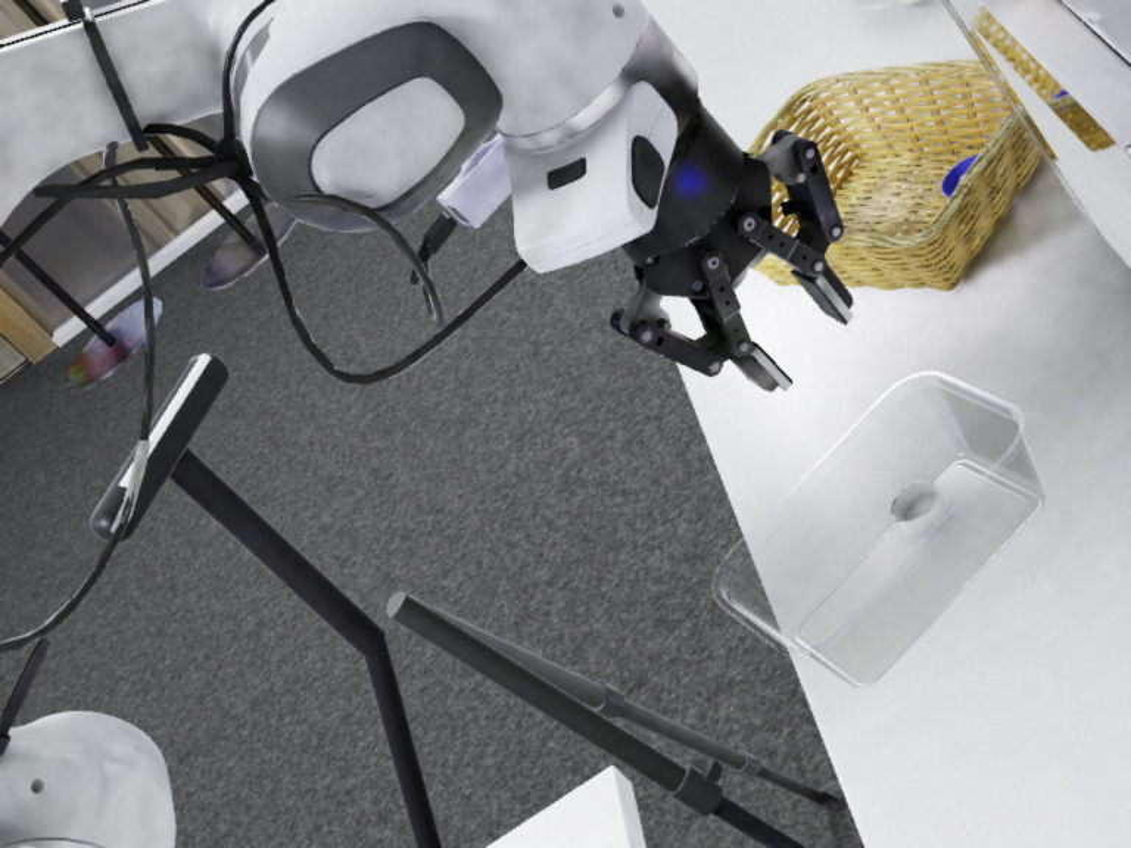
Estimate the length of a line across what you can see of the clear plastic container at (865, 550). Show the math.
Real size ≈ 17.6 cm
Endpoints: (774, 647), (1009, 400)
Size in the image = √((1009 − 774)² + (647 − 400)²) = 341 px
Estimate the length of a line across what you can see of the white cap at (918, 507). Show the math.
Real size ≈ 2.9 cm
Endpoints: (896, 522), (942, 492)
Size in the image = √((942 − 896)² + (522 − 492)²) = 55 px
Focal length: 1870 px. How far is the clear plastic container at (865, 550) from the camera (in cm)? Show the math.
Distance = focal length × real size / size in the image = 1870 × 17.6 / 341 = 96.5 cm
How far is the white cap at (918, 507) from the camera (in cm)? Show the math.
Distance = focal length × real size / size in the image = 1870 × 2.9 / 55 = 98.6 cm
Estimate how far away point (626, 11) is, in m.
0.822
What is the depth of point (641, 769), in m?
1.534
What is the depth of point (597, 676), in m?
2.685
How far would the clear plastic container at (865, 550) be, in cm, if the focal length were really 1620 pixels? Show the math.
Distance = focal length × real size / size in the image = 1620 × 17.6 / 341 = 83.6 cm
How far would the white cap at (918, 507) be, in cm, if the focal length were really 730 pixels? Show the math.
Distance = focal length × real size / size in the image = 730 × 2.9 / 55 = 38.5 cm
